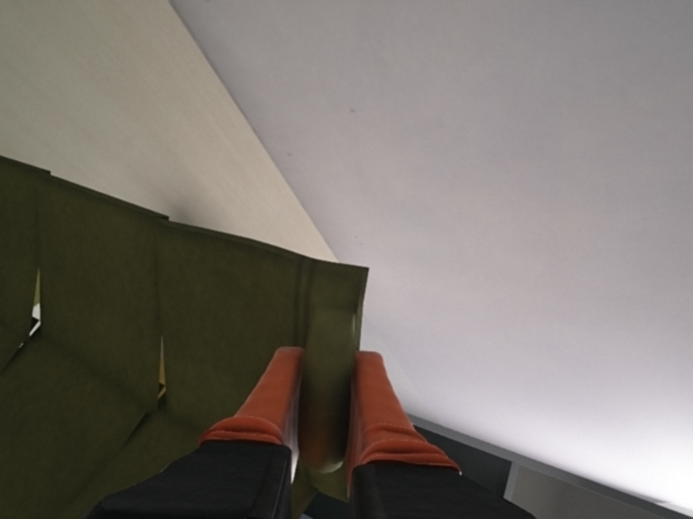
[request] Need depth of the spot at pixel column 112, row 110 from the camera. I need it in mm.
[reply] 427 mm.
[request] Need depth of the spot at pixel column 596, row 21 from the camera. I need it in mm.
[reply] 320 mm.
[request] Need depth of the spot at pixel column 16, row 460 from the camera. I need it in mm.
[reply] 182 mm.
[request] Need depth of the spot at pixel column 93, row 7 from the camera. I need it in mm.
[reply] 391 mm.
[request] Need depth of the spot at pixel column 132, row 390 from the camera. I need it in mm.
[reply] 186 mm.
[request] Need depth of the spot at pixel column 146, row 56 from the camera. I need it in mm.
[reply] 447 mm.
